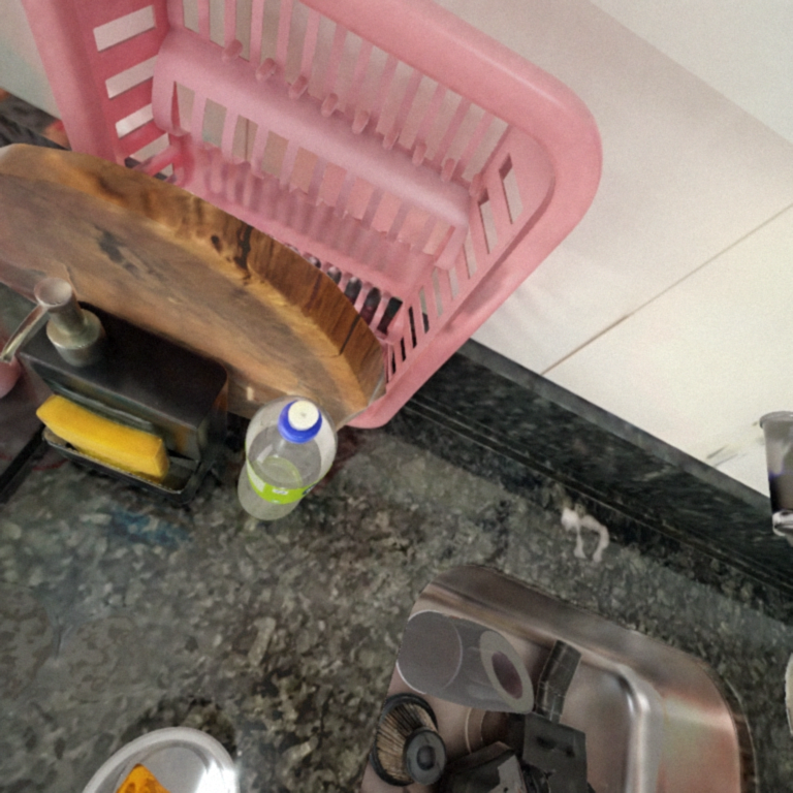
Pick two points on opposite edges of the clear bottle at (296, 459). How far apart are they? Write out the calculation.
True span: about 5.7 cm
Opposite edges: (245, 452), (331, 465)
Apparent span = sqrt((331 - 245)^2 + (465 - 452)^2) = 87 px
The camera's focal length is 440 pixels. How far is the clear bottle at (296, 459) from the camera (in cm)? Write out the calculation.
Distance = focal length * true span / apparent span = 440 * 5.7 / 87 = 28.8 cm
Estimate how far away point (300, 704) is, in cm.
40.6
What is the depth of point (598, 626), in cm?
58.5
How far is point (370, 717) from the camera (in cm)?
42.1
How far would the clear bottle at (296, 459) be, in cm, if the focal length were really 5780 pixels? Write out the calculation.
Distance = focal length * true span / apparent span = 5780 * 5.7 / 87 = 378.7 cm
